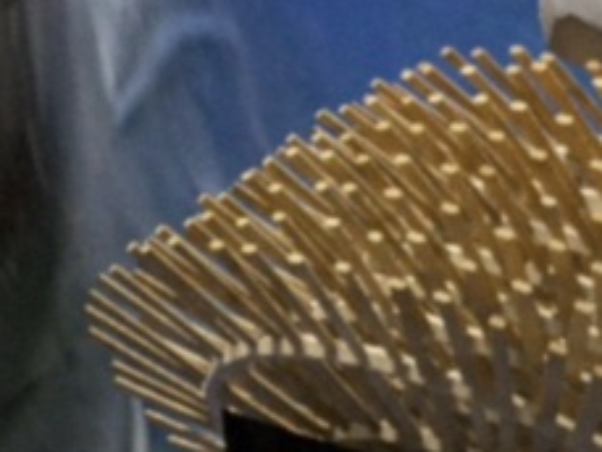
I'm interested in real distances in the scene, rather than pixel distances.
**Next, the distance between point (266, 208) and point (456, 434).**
About 0.11m

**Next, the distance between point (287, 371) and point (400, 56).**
About 0.33m

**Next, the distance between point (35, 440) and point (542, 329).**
About 0.22m

